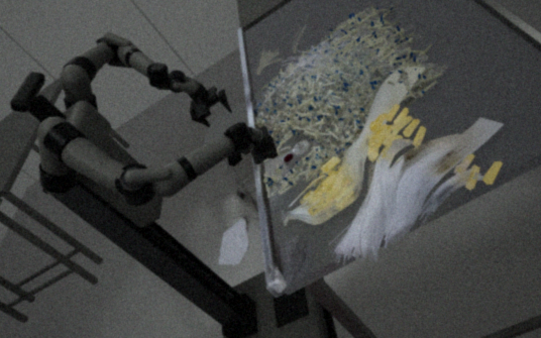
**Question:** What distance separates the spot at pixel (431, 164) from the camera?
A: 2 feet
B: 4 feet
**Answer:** B

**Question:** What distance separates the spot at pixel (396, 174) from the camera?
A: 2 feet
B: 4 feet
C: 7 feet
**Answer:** B

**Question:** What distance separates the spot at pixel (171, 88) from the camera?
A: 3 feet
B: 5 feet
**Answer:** B

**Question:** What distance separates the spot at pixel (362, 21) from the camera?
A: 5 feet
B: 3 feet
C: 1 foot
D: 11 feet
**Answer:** A

